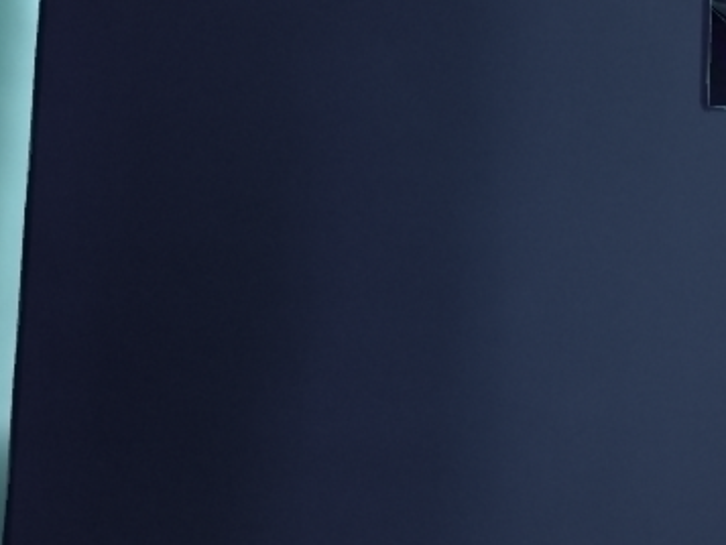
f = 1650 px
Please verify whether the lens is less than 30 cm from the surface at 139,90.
Yes
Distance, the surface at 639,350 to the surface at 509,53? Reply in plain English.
Close to 2.3 cm.
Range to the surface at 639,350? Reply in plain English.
That's 11.4 cm.
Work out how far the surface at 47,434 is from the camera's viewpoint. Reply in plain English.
11.6 cm.
